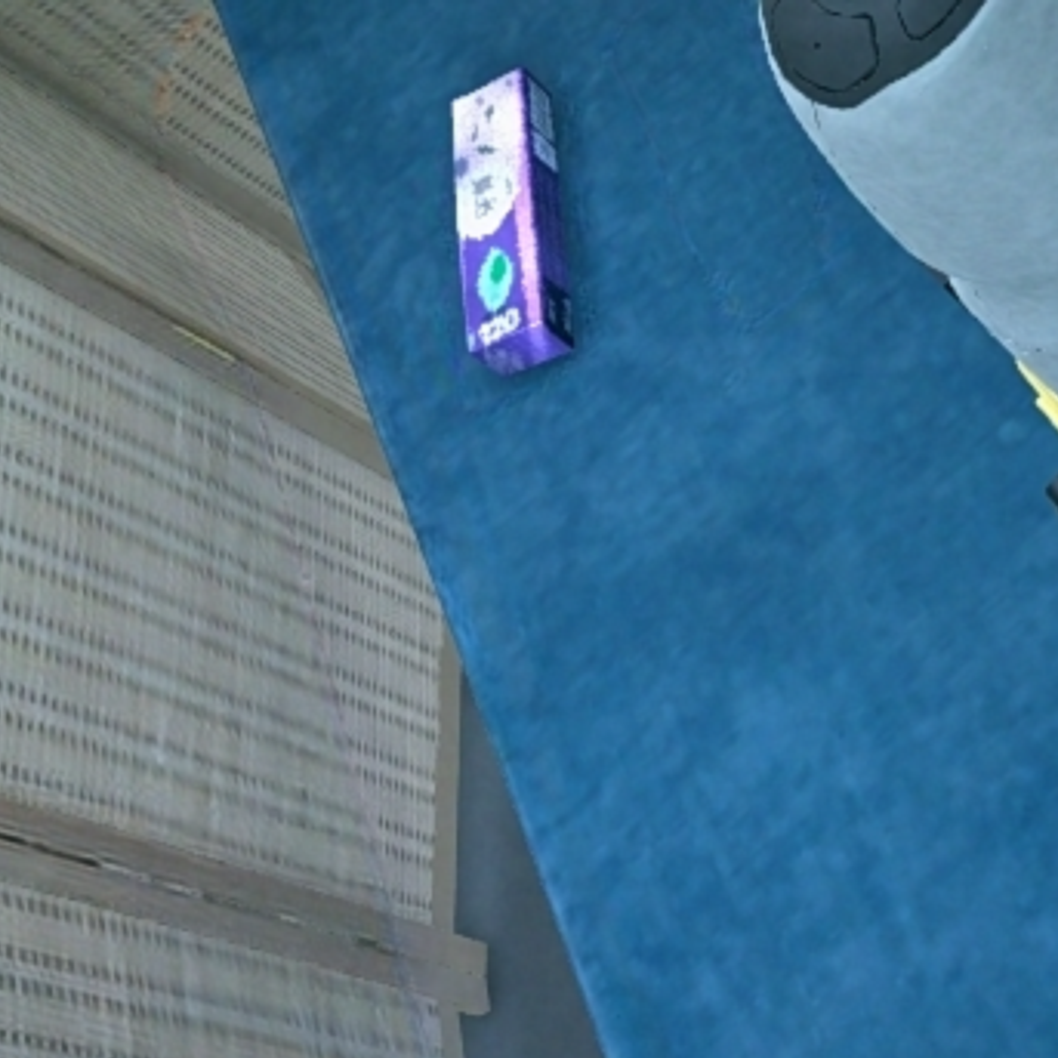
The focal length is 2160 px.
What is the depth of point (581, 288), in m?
1.274
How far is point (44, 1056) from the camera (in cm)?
156.2
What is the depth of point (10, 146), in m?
1.934
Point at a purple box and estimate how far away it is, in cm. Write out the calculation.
Position in the image: (522, 208)
Endpoints: (457, 227), (560, 217)
Apparent size = √((560 - 457)² + (227 - 217)²) = 103 px
Actual size ≈ 6.2 cm
Depth = focal length · actual size / apparent size = 2160 · 6.2 / 103 = 130.0 cm
